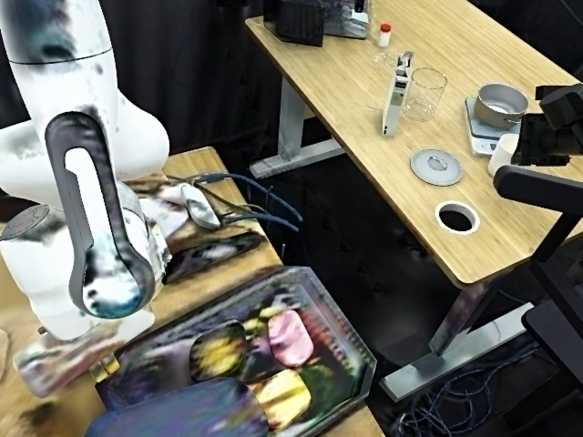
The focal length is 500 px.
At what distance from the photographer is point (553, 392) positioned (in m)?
1.277

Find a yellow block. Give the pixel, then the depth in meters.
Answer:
(279, 408), 0.822 meters

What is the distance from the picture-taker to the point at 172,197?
3.719ft

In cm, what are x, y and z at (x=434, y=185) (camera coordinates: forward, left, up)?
(111.3, -31.7, 7.3)

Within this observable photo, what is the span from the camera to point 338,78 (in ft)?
4.443

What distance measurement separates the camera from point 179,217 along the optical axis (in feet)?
3.558

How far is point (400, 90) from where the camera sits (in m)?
1.109

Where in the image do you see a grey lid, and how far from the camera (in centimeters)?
(439, 160), 115.7 centimeters

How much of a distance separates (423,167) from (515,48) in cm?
66.3

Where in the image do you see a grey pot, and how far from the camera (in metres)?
[499, 97], 1.267 metres

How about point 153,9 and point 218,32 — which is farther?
point 218,32

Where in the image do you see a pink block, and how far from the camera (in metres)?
[285,350], 0.899 metres

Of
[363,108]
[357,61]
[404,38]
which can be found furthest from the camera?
[404,38]

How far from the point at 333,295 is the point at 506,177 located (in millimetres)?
1358

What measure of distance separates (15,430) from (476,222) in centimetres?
92.2

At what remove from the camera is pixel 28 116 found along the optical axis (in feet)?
5.651

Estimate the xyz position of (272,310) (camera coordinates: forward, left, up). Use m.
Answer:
(0.962, 0.036, -0.176)

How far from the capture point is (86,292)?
52.7cm

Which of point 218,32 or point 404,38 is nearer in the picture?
point 404,38

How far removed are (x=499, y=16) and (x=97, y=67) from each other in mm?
2145

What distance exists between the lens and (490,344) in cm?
170.8
